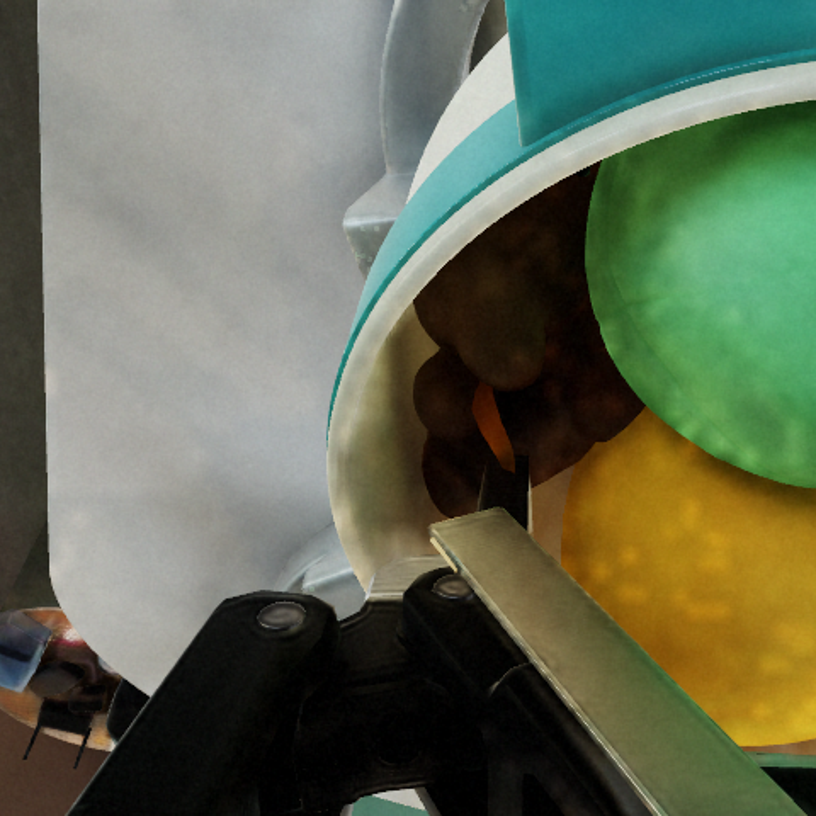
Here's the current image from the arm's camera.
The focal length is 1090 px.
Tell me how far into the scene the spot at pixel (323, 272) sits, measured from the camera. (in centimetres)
Depth: 22.1 cm.
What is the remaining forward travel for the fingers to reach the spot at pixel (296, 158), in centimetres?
Something like 4.9 cm.
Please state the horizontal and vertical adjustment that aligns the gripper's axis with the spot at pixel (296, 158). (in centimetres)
It's 7.9 cm left and 4.6 cm up.
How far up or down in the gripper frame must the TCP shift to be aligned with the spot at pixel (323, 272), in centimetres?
Should be 2.2 cm up.
